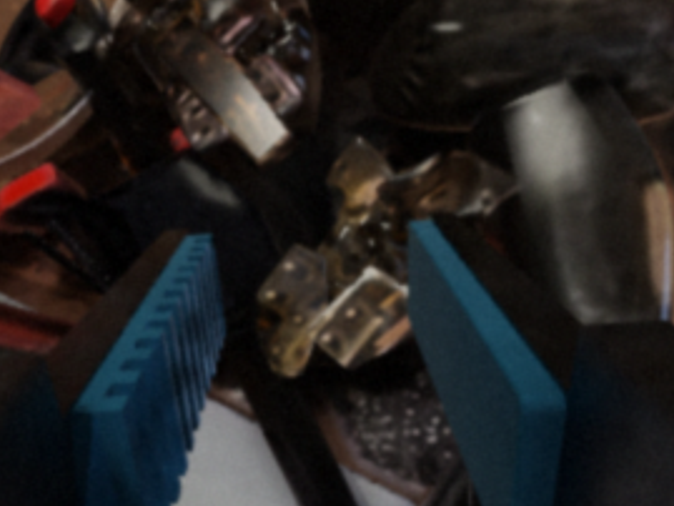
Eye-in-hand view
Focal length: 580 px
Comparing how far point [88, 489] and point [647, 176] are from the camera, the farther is point [647, 176].
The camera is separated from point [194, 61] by 24.1 cm.
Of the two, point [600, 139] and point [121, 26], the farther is point [121, 26].
